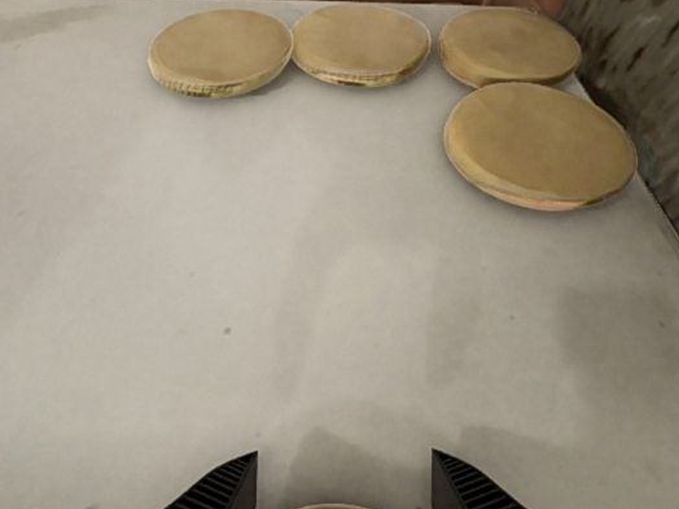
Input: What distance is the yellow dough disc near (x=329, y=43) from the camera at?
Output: Approximately 33cm.
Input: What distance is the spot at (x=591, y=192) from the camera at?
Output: Approximately 24cm.
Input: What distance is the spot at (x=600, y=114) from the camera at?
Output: Approximately 28cm.
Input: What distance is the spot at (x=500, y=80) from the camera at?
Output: Approximately 30cm.
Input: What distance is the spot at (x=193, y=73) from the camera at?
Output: Approximately 30cm.
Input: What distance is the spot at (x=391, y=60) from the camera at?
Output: Approximately 32cm.
